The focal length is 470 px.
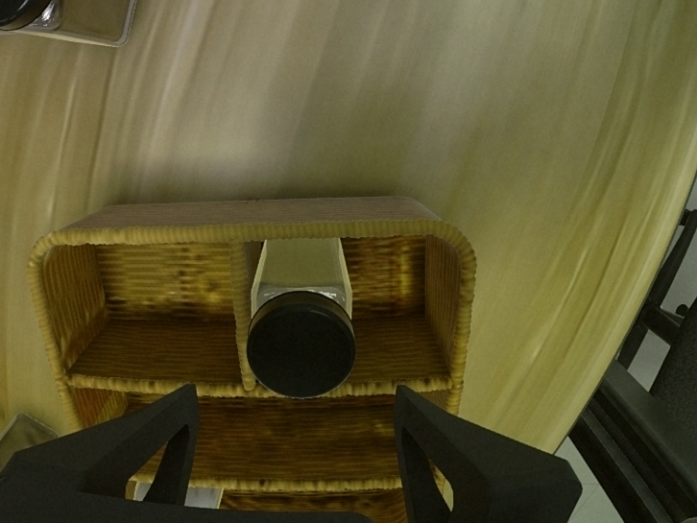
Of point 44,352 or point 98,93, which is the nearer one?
point 98,93

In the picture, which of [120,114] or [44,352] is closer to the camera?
[120,114]

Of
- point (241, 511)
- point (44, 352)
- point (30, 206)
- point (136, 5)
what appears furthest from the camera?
point (44, 352)

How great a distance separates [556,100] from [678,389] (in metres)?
0.728

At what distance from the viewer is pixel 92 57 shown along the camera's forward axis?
0.230 metres

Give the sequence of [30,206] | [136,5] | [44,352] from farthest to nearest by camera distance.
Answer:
1. [44,352]
2. [30,206]
3. [136,5]

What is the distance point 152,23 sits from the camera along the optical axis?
0.228 meters

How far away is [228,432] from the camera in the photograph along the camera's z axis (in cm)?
28.3

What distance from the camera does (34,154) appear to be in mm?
246

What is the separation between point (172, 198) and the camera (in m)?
0.264

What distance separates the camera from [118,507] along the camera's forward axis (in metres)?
0.065

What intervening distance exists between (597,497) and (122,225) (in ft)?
6.268

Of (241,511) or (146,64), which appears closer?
(241,511)

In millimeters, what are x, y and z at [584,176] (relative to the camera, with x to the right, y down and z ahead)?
(154, -54, 279)

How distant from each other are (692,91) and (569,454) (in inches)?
56.62

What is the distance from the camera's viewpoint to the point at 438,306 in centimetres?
25.3

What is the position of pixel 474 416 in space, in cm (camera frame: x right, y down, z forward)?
(9.6, 11.6, 33.6)

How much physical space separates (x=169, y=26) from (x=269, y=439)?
0.254 m

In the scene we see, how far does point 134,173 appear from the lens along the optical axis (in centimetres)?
25.7

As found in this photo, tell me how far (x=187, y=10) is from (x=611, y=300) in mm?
340

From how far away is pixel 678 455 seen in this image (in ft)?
1.411

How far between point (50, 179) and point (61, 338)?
10.6 centimetres

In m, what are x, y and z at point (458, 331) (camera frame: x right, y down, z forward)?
(0.052, 0.033, 0.217)
